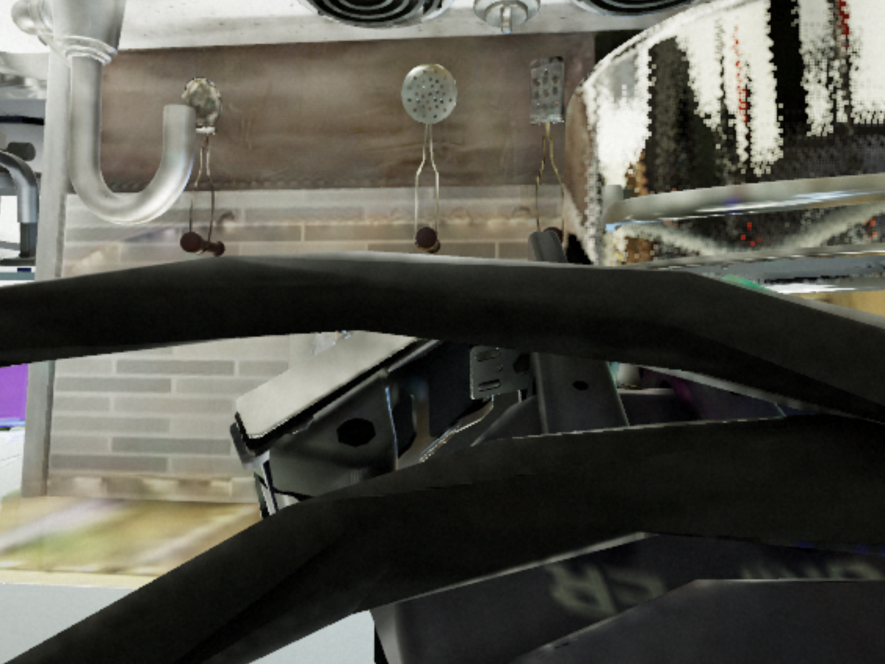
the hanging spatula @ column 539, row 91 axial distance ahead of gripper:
31.0 centimetres.
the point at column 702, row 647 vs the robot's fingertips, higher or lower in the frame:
Lower.
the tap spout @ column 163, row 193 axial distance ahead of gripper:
19.5 centimetres.
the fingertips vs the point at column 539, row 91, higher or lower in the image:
Lower.
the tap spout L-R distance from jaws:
Left by 22.2 centimetres.
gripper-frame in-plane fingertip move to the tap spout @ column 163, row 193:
Left by 22.2 centimetres / down by 4.5 centimetres.
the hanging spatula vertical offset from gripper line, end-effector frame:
Up by 0.3 centimetres.
